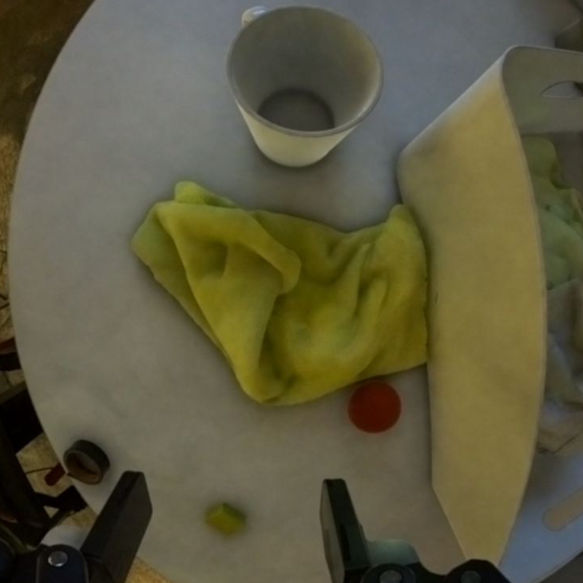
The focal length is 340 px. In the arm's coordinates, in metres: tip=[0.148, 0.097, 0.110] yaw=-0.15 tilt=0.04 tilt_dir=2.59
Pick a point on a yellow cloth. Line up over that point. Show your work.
Yellow cloth: pixel (277, 300)
Going straight down, the gripper lands at: (254, 364)
Offset right in the image ≈ 0.015 m
Offset up in the image ≈ 0.040 m
Image right, in the arm's axes = (cos(yaw), sin(yaw)) = (cos(-0.15), sin(-0.15)) = (0.989, -0.149)
Image up, in the arm's axes = (-sin(yaw), cos(yaw)) = (0.149, 0.989)
Move = offset right × image right + offset up × image up = 0.015 × (0.989, -0.149) + 0.040 × (0.149, 0.989) = (0.021, 0.037) m
Goal = tip + move = (0.148, 0.097) + (0.021, 0.037) = (0.169, 0.134) m
Distance to move = √(0.021² + 0.037²) = 0.043 m
Lined up already (within 0.02 m)? 0.043 ≥ 0.02, so no
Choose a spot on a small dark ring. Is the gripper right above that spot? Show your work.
Small dark ring: pixel (97, 459)
Going straight down, the gripper lands at: (254, 364)
Offset right in the image ≈ -0.160 m
Offset up in the image ≈ -0.134 m
Image right, in the arm's axes = (cos(yaw), sin(yaw)) = (cos(-0.15), sin(-0.15)) = (0.989, -0.149)
Image up, in the arm's axes = (-sin(yaw), cos(yaw)) = (0.149, 0.989)
Move = offset right × image right + offset up × image up = -0.160 × (0.989, -0.149) + (-0.134) × (0.149, 0.989) = (-0.178, -0.109) m
Goal = tip + move = (0.148, 0.097) + (-0.178, -0.109) = (-0.030, -0.012) m
Distance to move = √((-0.178)² + (-0.109)²) = 0.209 m
Lined up (within 0.02 m)? 0.209 ≥ 0.02, so no
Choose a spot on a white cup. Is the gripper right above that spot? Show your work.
White cup: pixel (295, 101)
Going straight down, the gripper lands at: (254, 364)
Offset right in the image ≈ 0.030 m
Offset up in the image ≈ 0.194 m
Image right, in the arm's axes = (cos(yaw), sin(yaw)) = (cos(-0.15), sin(-0.15)) = (0.989, -0.149)
Image up, in the arm's axes = (-sin(yaw), cos(yaw)) = (0.149, 0.989)
Move = offset right × image right + offset up × image up = 0.030 × (0.989, -0.149) + 0.194 × (0.149, 0.989) = (0.059, 0.187) m
Goal = tip + move = (0.148, 0.097) + (0.059, 0.187) = (0.207, 0.284) m
Distance to move = √(0.059² + 0.187²) = 0.196 m
Lined up (within 0.02 m)? 0.196 ≥ 0.02, so no
